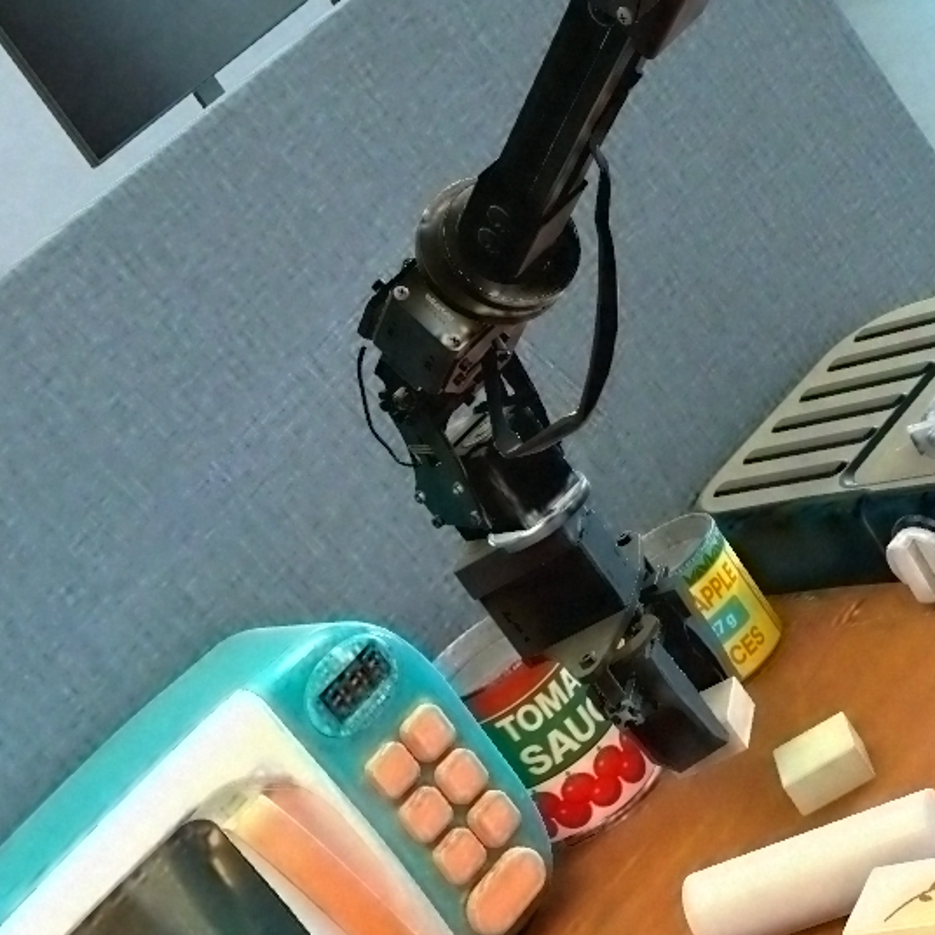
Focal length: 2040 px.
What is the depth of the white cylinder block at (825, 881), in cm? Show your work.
True span ≈ 2.9 cm
Endpoints: (808, 832), (839, 917)
Apparent span = √((839 - 808)² + (917 - 832)²) = 90 px
Distance = focal length × true span / apparent span = 2040 × 2.9 / 90 = 65.7 cm
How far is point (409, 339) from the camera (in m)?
0.632
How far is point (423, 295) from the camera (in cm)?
62.4
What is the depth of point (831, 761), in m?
0.732
